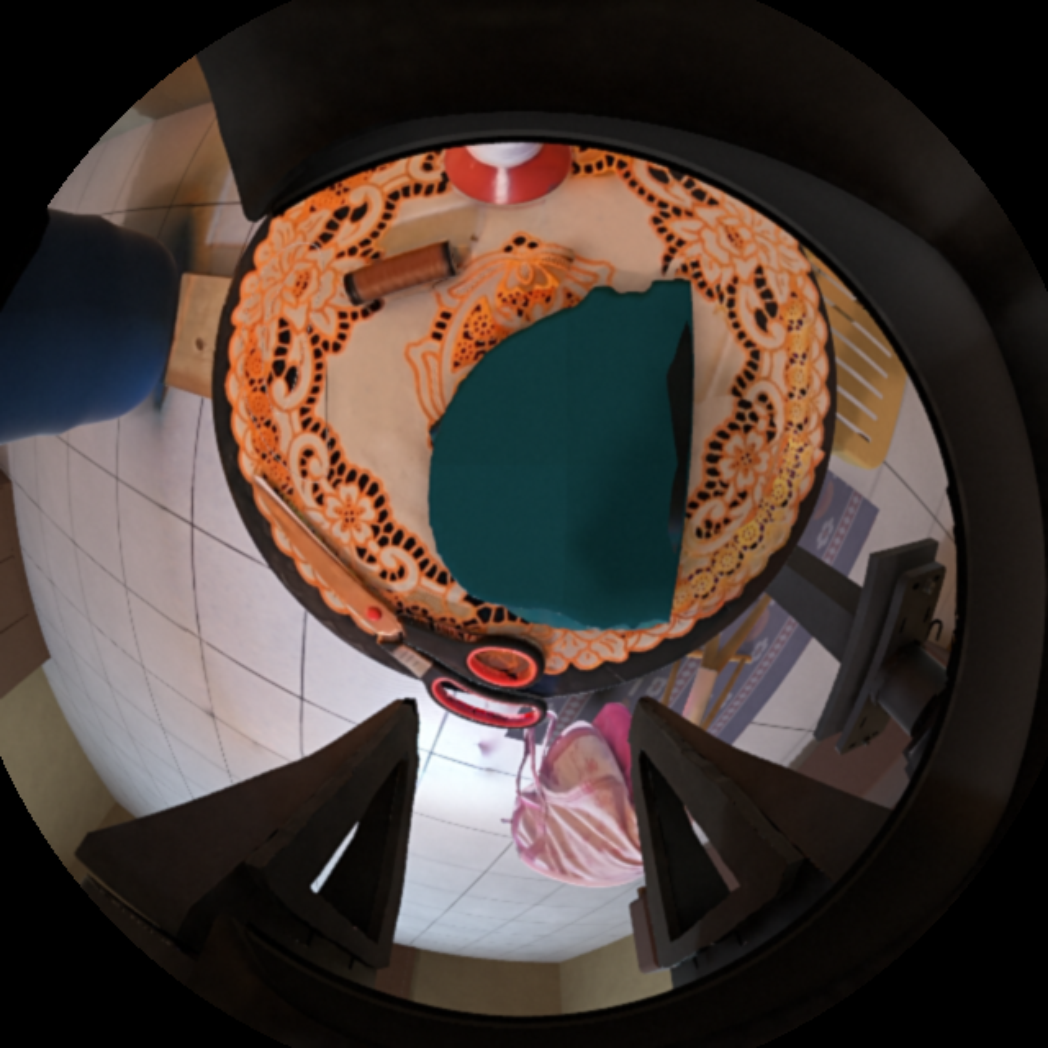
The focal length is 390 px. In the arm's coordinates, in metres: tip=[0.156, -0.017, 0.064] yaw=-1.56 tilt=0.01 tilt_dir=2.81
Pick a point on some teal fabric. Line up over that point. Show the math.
Teal fabric: at (560, 431)
Spot straight below the gripper: (524, 541)
Gap right in the image ~ 0.019 m
Gap up in the image ~ 0.061 m
Image right, in the arm's axes = (cos(yaw), sin(yaw)) = (cos(-1.56), sin(-1.56)) = (0.011, -1.000)
Image up, in the arm's axes = (-sin(yaw), cos(yaw)) = (1.000, 0.011)
Move = gap right * image right + gap up * image up = 0.019 * (0.011, -1.000) + 0.061 * (1.000, 0.011) = (0.061, -0.018) m
Target = tip + move = (0.156, -0.017) + (0.061, -0.018) = (0.217, -0.035) m
Distance to move = sqrt(0.061**2 + (-0.018)**2) = 0.064 m
Lined up to begin with (within 0.02 m)? 0.064 >= 0.02, so no
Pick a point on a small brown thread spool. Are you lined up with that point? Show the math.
Small brown thread spool: at (400, 275)
Spot straight below the gripper: (524, 541)
Gap right in the image ~ -0.062 m
Gap up in the image ~ 0.144 m
Image right, in the arm's axes = (cos(yaw), sin(yaw)) = (cos(-1.56), sin(-1.56)) = (0.011, -1.000)
Image up, in the arm's axes = (-sin(yaw), cos(yaw)) = (1.000, 0.011)
Move = gap right * image right + gap up * image up = -0.062 * (0.011, -1.000) + 0.144 * (1.000, 0.011) = (0.143, 0.064) m
Target = tip + move = (0.156, -0.017) + (0.143, 0.064) = (0.299, 0.047) m
Distance to move = sqrt(0.143**2 + 0.064**2) = 0.157 m
Lined up (within 0.02 m)? 0.157 >= 0.02, so no
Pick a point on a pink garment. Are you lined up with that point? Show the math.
Pink garment: at (582, 824)
Spot straight below the gripper: (524, 541)
Gap right in the image ~ 0.062 m
Gap up in the image ~ -0.320 m
Image right, in the arm's axes = (cos(yaw), sin(yaw)) = (cos(-1.56), sin(-1.56)) = (0.011, -1.000)
Image up, in the arm's axes = (-sin(yaw), cos(yaw)) = (1.000, 0.011)
Move = gap right * image right + gap up * image up = 0.062 * (0.011, -1.000) + (-0.320) * (1.000, 0.011) = (-0.319, -0.066) m
Target = tip + move = (0.156, -0.017) + (-0.319, -0.066) = (-0.163, -0.083) m
Distance to move = sqrt((-0.319)**2 + (-0.066)**2) = 0.326 m
Lined up (within 0.02 m)? 0.326 >= 0.02, so no
